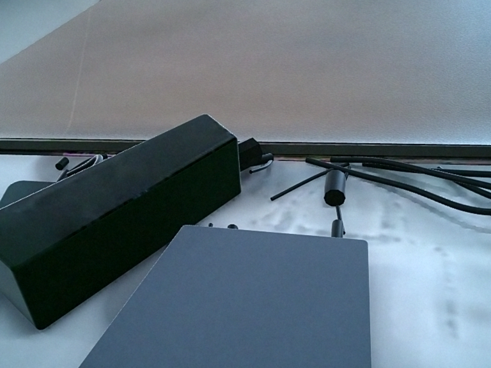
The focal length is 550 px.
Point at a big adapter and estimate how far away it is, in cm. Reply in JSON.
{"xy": [121, 211], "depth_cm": 37.2}
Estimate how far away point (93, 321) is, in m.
0.359
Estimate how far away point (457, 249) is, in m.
0.380
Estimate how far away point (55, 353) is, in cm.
33.9
